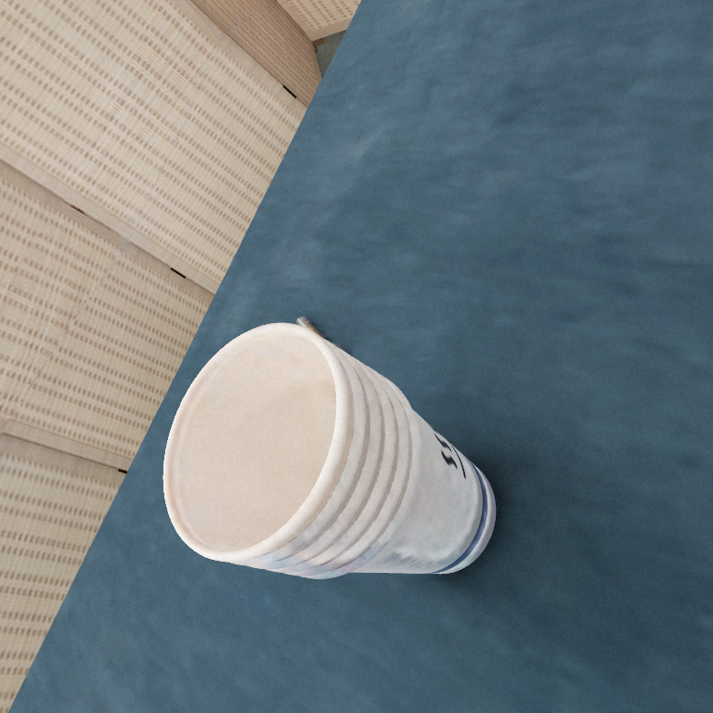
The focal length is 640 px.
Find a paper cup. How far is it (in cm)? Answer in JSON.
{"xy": [222, 499], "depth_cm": 22.1}
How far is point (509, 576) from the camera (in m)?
0.258
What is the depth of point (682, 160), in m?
0.284
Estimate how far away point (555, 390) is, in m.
0.277
